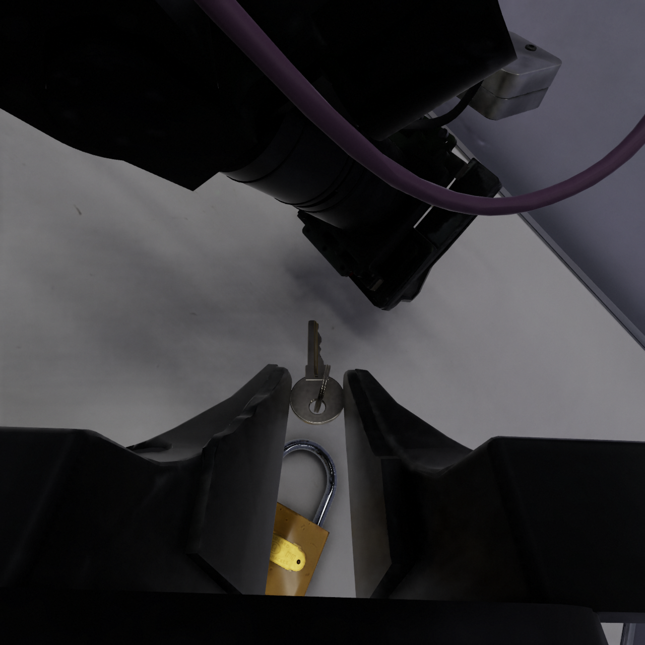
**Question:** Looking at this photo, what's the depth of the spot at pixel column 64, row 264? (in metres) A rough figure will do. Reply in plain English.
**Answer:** About 0.29 meters from the camera.

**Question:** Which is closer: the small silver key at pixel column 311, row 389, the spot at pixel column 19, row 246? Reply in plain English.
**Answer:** The small silver key at pixel column 311, row 389 is nearer.

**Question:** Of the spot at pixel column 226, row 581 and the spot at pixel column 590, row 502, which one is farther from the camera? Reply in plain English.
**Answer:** The spot at pixel column 226, row 581 is more distant.

